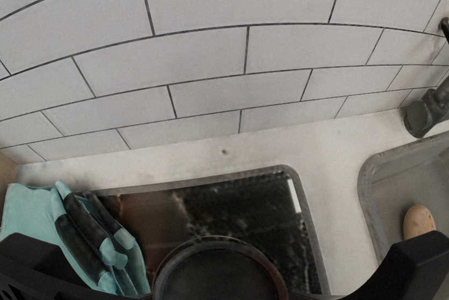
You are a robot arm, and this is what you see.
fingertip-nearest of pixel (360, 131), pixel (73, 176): pixel (73, 176)
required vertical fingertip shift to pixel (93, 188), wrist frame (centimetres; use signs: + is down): -5
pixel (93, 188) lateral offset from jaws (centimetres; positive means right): -11
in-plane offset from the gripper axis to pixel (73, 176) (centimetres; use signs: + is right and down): [-14, -5]
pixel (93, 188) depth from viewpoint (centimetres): 18
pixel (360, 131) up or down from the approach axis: up
